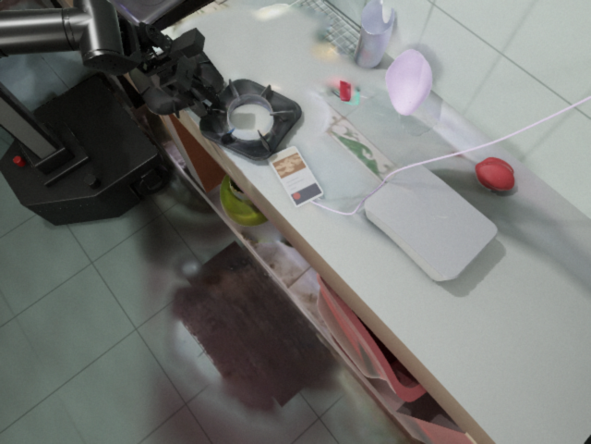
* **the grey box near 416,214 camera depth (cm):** 92.4
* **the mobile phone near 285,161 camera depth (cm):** 105.5
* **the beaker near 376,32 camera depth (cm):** 117.9
